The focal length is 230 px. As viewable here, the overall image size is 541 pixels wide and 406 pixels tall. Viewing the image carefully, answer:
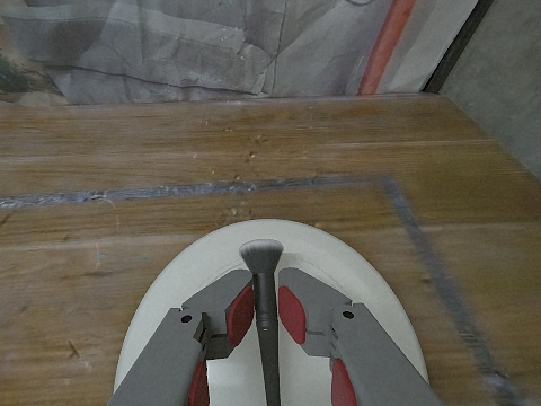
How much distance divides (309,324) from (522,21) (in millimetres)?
584

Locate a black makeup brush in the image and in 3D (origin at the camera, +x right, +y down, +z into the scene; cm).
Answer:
(265, 259), at (-0.5, 4.4, 17.7)

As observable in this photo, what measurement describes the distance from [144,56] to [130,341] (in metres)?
0.475

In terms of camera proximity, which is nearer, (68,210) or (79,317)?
(79,317)

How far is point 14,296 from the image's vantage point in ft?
0.775

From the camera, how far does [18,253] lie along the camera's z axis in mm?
266

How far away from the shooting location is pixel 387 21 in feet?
1.408

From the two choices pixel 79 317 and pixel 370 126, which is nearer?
pixel 79 317

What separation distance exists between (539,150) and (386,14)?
1.075 ft

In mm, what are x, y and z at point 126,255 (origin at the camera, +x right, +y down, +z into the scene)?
(-175, 64, 270)

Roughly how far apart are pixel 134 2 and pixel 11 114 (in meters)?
0.354

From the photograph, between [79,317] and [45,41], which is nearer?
[79,317]

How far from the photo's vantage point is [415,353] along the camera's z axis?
204 mm

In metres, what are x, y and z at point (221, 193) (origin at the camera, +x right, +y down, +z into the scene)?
(-0.074, -0.014, 0.336)

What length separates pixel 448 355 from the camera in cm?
22.3

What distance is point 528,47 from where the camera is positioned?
0.389 meters

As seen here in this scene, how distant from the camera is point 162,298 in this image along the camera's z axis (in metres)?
0.207

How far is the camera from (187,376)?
3.63 inches
